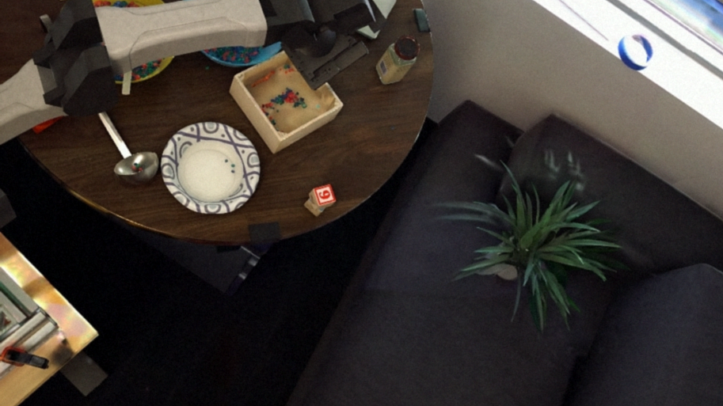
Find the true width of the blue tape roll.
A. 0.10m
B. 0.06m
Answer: A.
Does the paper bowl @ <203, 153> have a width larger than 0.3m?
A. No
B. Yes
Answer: A.
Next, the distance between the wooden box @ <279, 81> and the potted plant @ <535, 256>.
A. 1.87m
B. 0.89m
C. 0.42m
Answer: B.
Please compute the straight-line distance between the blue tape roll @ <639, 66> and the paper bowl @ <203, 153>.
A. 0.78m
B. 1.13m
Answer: B.
